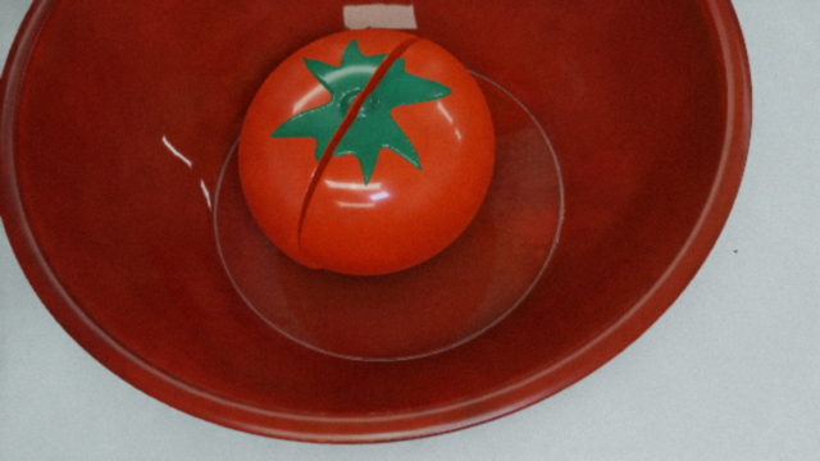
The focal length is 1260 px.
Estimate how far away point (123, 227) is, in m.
0.298
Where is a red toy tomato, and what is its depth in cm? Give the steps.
Location: (434, 173)
Edges: (348, 273), (470, 74)
Size in the image = sqrt((470 - 348)^2 + (273 - 74)^2) = 233 px
Physical size ≈ 5.3 cm
Depth = focal length * physical size / size in the image = 1260 * 5.3 / 233 = 28.7 cm
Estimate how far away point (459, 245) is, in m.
0.309
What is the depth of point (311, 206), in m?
0.272
